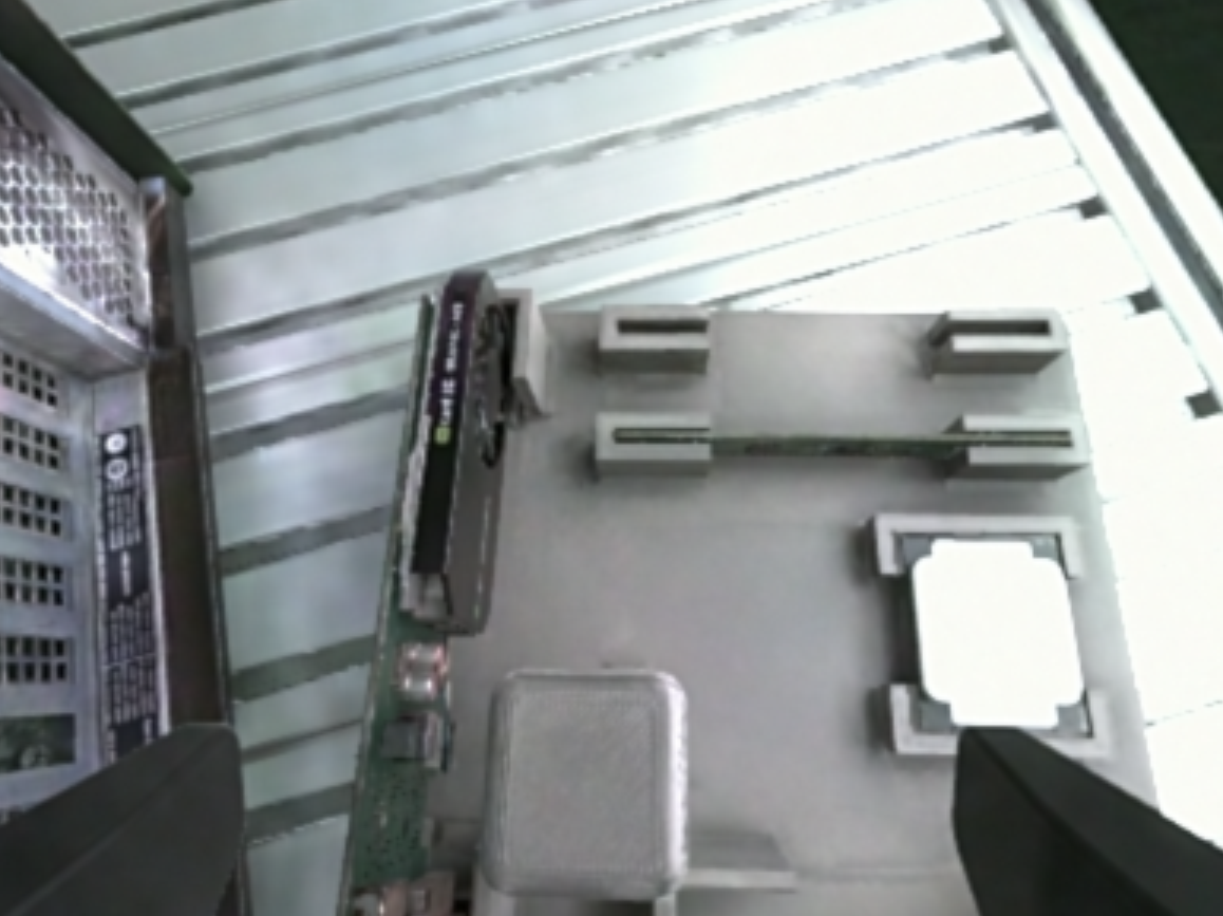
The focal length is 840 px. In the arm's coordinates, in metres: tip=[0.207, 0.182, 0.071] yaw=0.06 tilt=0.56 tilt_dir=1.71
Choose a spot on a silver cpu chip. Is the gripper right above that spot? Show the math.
Silver cpu chip: pixel (1009, 625)
Where the gripper would land: (624, 739)
Error right in the picture: about 0.105 m
Error up in the picture: about 0.023 m
Picture right, in the arm's axes = (cos(yaw), sin(yaw)) = (cos(0.06), sin(0.06)) = (0.998, 0.060)
Picture up, in the arm's axes = (-sin(yaw), cos(yaw)) = (-0.060, 0.998)
Move = error right * picture right + error up * picture up = 0.105 * (0.998, 0.060) + 0.023 * (-0.060, 0.998) = (0.103, 0.029) m
Target = tip + move = (0.207, 0.182) + (0.103, 0.029) = (0.310, 0.211) m
Distance to move = sqrt(0.103^2 + 0.029^2) = 0.107 m
Lined up (within 0.02 m)? 0.107 >= 0.02, so no
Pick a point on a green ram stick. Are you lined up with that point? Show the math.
Green ram stick: pixel (952, 445)
Where the gripper would land: (624, 739)
Error right in the picture: about 0.094 m
Error up in the picture: about 0.074 m
Picture right, in the arm's axes = (cos(yaw), sin(yaw)) = (cos(0.06), sin(0.06)) = (0.998, 0.060)
Picture up, in the arm's axes = (-sin(yaw), cos(yaw)) = (-0.060, 0.998)
Move = error right * picture right + error up * picture up = 0.094 * (0.998, 0.060) + 0.074 * (-0.060, 0.998) = (0.089, 0.079) m
Target = tip + move = (0.207, 0.182) + (0.089, 0.079) = (0.296, 0.261) m
Distance to move = sqrt(0.089^2 + 0.079^2) = 0.119 m
Lined up (within 0.02 m)? 0.119 >= 0.02, so no
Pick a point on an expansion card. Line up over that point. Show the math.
Expansion card: pixel (441, 486)
Where the gripper would land: (624, 739)
Error right in the picture: about -0.046 m
Error up in the picture: about 0.050 m
Picture right, in the arm's axes = (cos(yaw), sin(yaw)) = (cos(0.06), sin(0.06)) = (0.998, 0.060)
Picture up, in the arm's axes = (-sin(yaw), cos(yaw)) = (-0.060, 0.998)
Move = error right * picture right + error up * picture up = -0.046 * (0.998, 0.060) + 0.050 * (-0.060, 0.998) = (-0.049, 0.047) m
Target = tip + move = (0.207, 0.182) + (-0.049, 0.047) = (0.158, 0.229) m
Distance to move = sqrt((-0.049)^2 + 0.047^2) = 0.068 m
Lined up already (within 0.02 m)? 0.068 >= 0.02, so no
